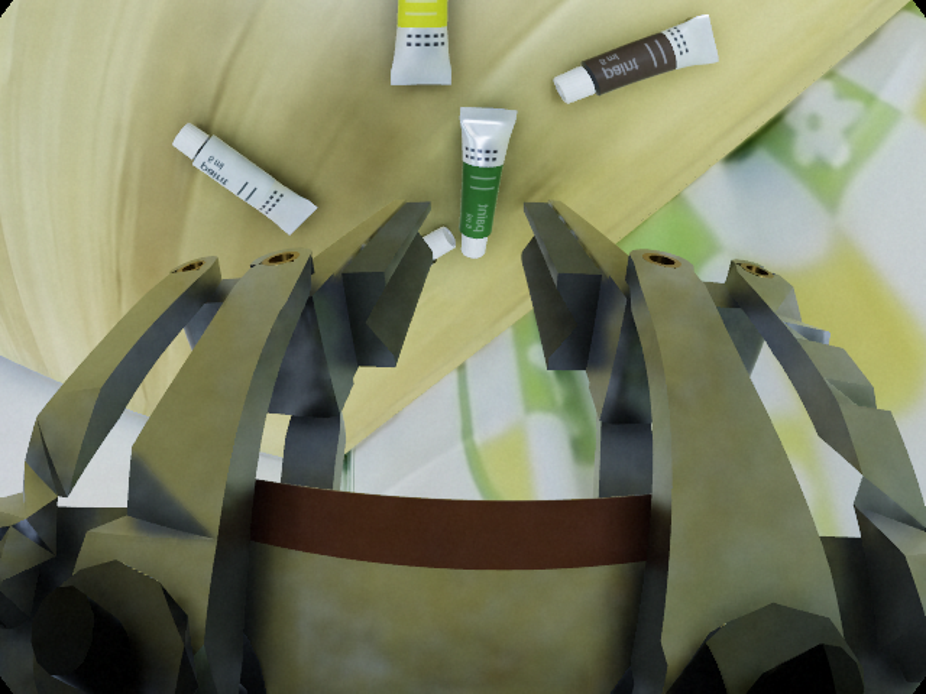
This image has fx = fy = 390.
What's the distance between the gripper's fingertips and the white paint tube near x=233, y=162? Roughly 0.093 m
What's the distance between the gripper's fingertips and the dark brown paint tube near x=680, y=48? Roughly 0.097 m
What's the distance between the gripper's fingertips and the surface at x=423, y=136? Roughly 0.045 m
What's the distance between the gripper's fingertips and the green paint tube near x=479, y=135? Roughly 0.037 m
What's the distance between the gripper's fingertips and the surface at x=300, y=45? Roughly 0.088 m
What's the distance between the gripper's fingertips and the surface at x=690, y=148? Roughly 0.104 m
